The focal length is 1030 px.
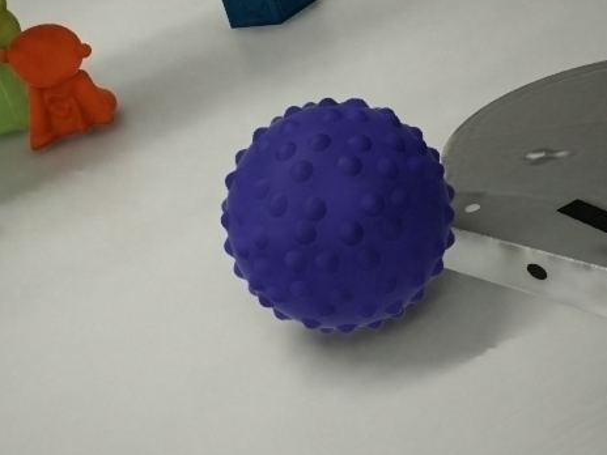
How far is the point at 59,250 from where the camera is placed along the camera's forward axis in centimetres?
54.5

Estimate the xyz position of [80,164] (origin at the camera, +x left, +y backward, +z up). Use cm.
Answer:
(14.3, -65.8, 4.1)

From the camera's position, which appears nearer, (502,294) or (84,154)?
(502,294)

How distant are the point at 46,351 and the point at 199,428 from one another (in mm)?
115

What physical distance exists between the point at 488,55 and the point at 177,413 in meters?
0.33

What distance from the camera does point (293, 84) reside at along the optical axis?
2.203 feet

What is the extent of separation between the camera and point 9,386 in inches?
17.02

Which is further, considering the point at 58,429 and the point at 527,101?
the point at 527,101

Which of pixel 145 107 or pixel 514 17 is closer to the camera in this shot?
pixel 514 17

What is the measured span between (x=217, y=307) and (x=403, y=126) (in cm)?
12.3

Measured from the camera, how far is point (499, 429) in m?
0.32

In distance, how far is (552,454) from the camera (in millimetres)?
303

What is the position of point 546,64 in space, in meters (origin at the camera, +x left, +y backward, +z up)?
(-0.133, -0.572, 0.089)

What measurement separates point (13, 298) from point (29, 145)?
24.2 cm

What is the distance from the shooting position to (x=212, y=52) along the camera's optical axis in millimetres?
795

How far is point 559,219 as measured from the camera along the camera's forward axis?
0.38 m

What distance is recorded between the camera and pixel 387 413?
1.123 ft
